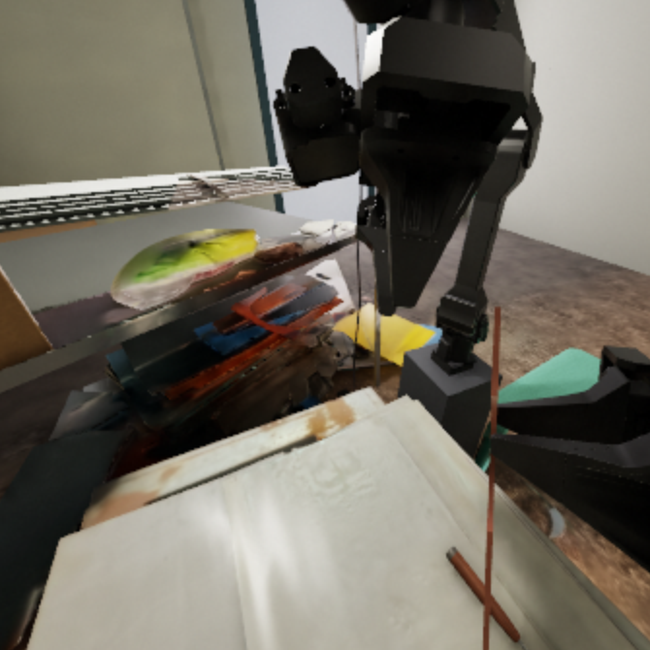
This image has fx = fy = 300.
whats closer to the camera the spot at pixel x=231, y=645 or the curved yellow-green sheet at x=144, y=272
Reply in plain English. I'd say the spot at pixel x=231, y=645.
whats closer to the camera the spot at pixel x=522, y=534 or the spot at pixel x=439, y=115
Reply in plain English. I'd say the spot at pixel x=439, y=115.
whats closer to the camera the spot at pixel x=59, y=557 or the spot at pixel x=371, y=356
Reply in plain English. I'd say the spot at pixel x=59, y=557.
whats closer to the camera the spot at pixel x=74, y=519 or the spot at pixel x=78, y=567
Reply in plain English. I'd say the spot at pixel x=78, y=567.
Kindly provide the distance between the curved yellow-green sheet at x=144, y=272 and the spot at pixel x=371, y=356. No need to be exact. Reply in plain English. Roughly 81 cm.
